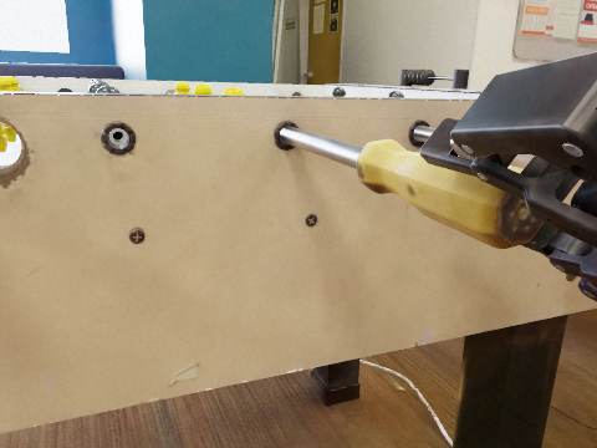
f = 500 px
From the viewpoint of this photo, the spot at column 115, row 357 is 461 mm away.
The distance from the camera to the spot at column 440, row 247 is 577 mm.
The spot at column 219, row 371 sits 508 mm from the camera.
Measured from the camera, the spot at column 490, row 103 is 160 mm away.
Seen from the camera, the spot at column 90, row 200 lies at a depth of 415 mm.
